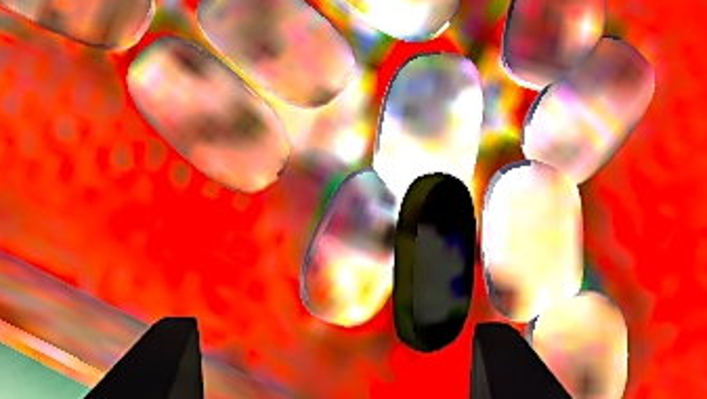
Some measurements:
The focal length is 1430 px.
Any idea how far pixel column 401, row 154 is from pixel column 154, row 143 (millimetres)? 30 mm
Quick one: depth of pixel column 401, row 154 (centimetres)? 16.2 cm
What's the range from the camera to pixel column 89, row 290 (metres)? 0.167 m
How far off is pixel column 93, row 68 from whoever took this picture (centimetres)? 16.9 cm
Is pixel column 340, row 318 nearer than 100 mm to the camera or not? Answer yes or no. no
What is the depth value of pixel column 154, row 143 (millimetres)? 168 mm
